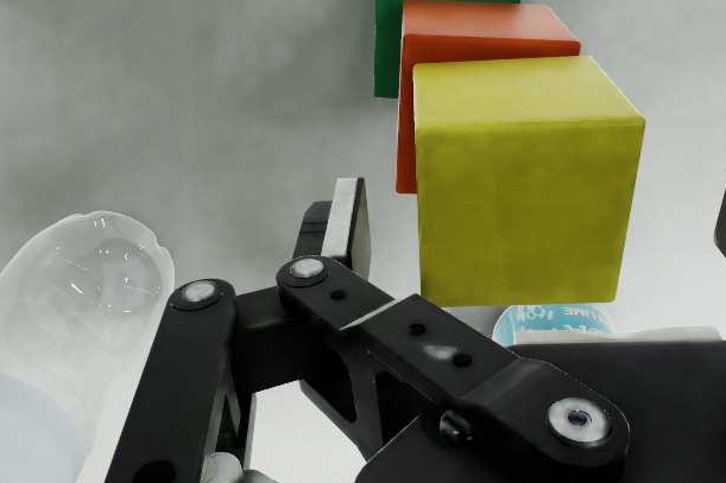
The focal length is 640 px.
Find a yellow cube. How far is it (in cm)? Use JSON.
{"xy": [522, 128], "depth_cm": 13.7}
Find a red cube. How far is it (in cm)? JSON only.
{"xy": [474, 37], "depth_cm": 17.6}
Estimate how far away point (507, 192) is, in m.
0.14
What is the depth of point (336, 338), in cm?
10.0
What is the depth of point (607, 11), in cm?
26.5
